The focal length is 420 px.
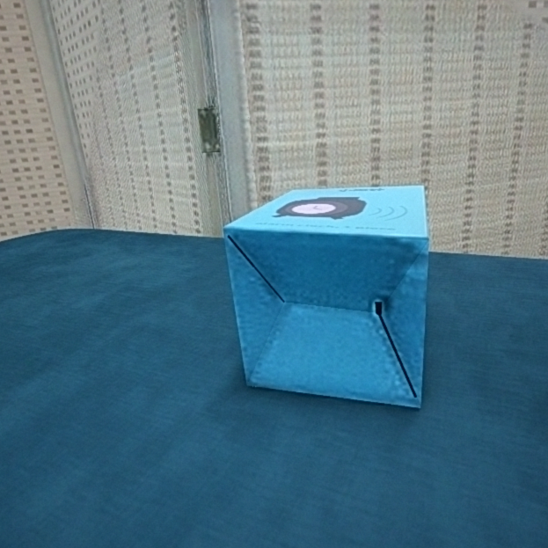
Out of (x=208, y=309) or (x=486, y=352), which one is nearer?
(x=486, y=352)

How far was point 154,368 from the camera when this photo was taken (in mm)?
201

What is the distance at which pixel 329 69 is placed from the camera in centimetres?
44.7

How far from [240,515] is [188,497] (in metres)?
0.018

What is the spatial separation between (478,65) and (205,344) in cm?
47.5

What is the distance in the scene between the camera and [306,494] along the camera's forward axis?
12.7cm

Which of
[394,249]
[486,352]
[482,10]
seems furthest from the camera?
[482,10]

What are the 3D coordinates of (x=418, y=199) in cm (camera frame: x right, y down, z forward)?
(6.3, -3.3, 18.4)

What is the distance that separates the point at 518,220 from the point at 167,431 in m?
0.567

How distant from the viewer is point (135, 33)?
520 mm

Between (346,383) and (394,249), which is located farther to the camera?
(346,383)

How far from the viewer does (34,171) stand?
816 mm

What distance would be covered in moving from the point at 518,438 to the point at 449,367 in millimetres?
45

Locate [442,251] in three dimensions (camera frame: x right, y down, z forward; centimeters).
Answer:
(21.9, -3.0, 54.9)

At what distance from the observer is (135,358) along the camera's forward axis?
0.212 metres

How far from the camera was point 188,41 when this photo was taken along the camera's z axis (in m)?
0.435

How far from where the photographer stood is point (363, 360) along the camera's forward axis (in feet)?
0.531

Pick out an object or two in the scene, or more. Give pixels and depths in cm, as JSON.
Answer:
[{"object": "light blue box", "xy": [326, 327], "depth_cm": 16.4}]
